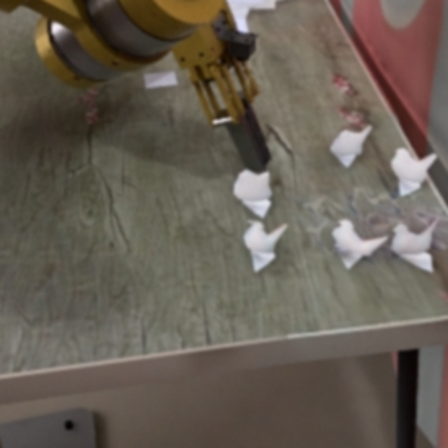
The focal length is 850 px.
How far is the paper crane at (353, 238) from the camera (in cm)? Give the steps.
Physical size: about 4.2 cm
Endpoints: (340, 225), (370, 255)
Size in the image = sqrt((370 - 340)^2 + (255 - 225)^2) = 42 px
Depth = focal length * physical size / size in the image = 850 * 4.2 / 42 = 85.0 cm
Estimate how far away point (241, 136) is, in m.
0.932
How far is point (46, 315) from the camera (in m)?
0.784
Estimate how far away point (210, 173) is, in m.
0.986
